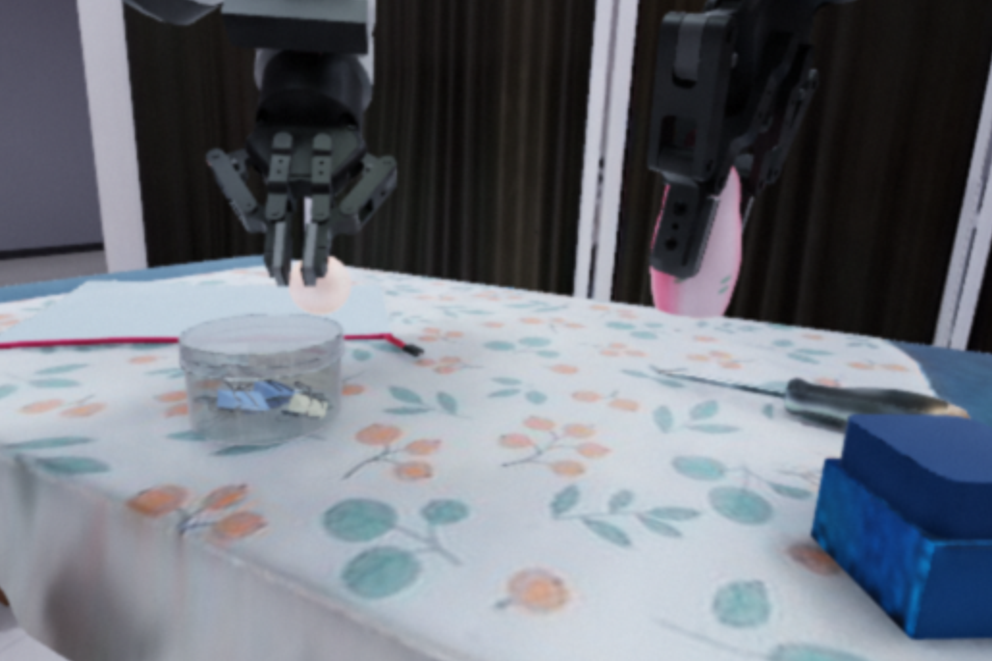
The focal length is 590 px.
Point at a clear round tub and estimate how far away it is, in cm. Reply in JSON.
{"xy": [314, 407], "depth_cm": 34.6}
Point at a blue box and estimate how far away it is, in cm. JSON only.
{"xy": [898, 486], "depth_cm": 22.0}
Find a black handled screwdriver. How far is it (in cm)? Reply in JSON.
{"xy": [892, 401], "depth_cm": 36.4}
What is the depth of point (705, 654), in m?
0.200
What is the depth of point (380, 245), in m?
1.136
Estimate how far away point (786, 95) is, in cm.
26.1
